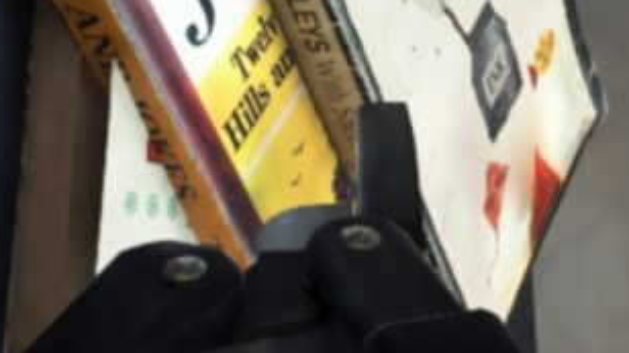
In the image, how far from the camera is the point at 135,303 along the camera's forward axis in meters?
0.11

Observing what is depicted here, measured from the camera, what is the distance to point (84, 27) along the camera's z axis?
7.95 inches

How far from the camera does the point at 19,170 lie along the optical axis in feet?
0.70

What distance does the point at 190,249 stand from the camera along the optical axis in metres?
0.12

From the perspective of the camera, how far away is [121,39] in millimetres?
201

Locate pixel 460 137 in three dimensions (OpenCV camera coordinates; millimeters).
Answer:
(35, -9, 280)

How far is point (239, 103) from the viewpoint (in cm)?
22.8

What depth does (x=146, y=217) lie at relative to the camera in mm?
217

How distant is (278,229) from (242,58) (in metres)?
0.10

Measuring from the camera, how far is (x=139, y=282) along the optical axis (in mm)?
117

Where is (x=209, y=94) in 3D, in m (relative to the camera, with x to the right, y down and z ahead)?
(-0.019, -0.015, 0.219)

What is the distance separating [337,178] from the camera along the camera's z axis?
0.855 feet

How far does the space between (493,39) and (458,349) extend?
0.20 meters

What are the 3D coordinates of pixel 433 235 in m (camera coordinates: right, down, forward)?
(0.027, 0.014, 0.271)

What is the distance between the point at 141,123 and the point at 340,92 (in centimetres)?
4.7

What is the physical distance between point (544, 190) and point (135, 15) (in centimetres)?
16.1

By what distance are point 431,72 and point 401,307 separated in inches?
6.27
